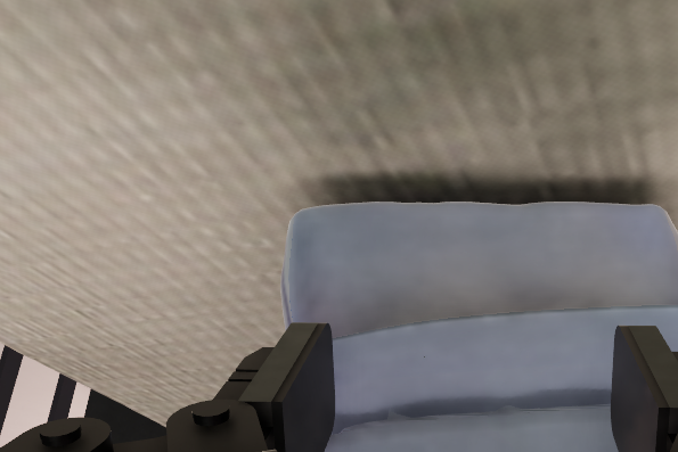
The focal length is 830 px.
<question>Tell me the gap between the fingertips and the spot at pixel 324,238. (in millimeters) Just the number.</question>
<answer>74</answer>
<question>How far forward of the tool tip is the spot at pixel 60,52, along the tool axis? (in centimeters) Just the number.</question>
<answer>5.0</answer>
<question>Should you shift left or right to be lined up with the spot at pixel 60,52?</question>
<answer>left</answer>
